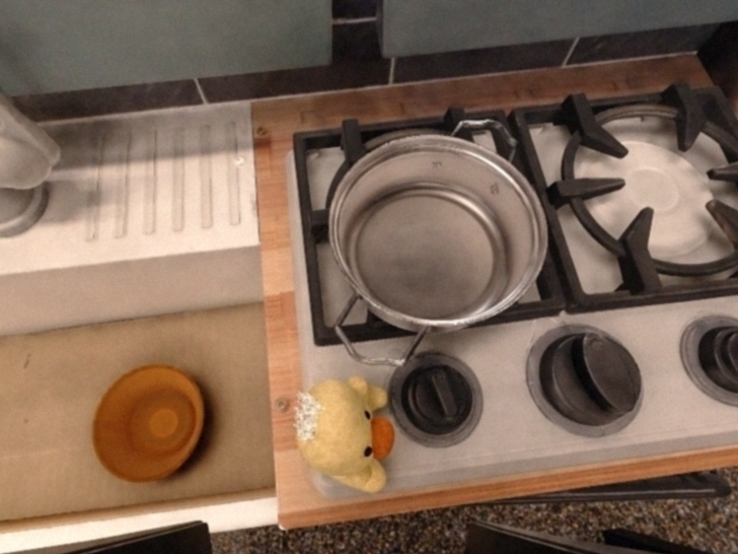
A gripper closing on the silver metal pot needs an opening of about 9.7 centimeters.
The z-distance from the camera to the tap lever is 21.2 centimeters.
